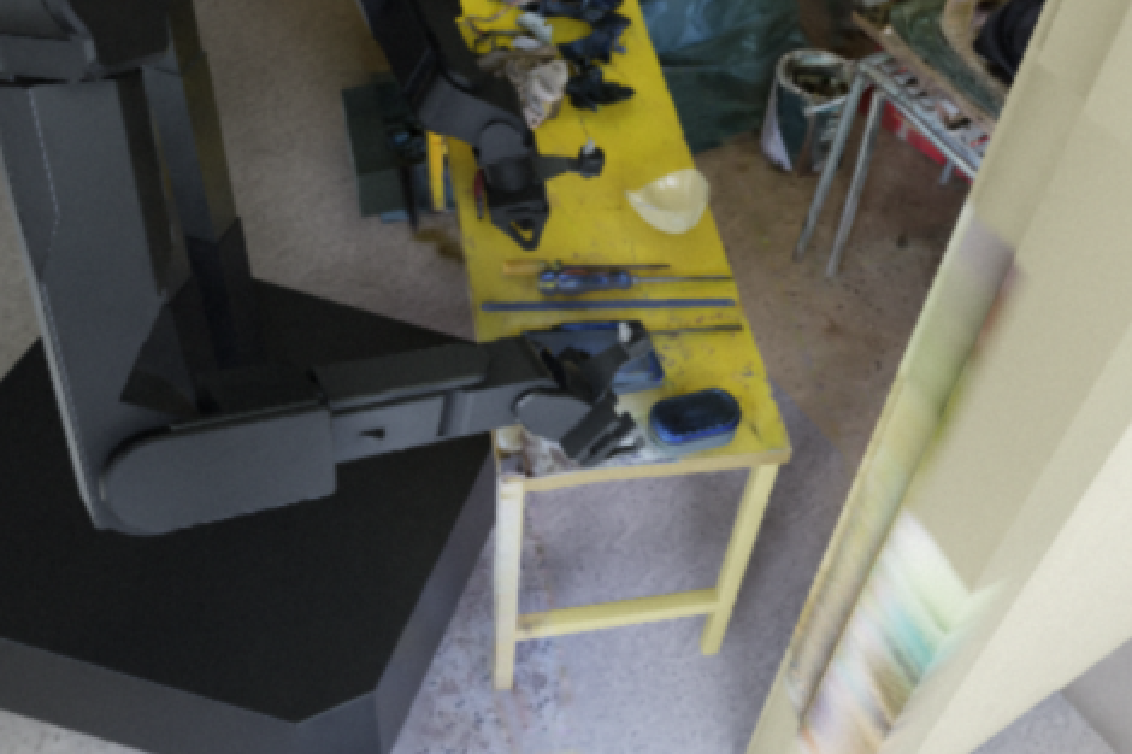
What's the length of the vector from the dark oval case at 699,429 to the metal chair at 863,152 in m? -> 0.9 m
longest dimension the dark oval case at 699,429
Answer in m. -> 0.1 m
I'm wondering whether the dark oval case at 699,429 is less wide than 0.05 m. True or false? -> false
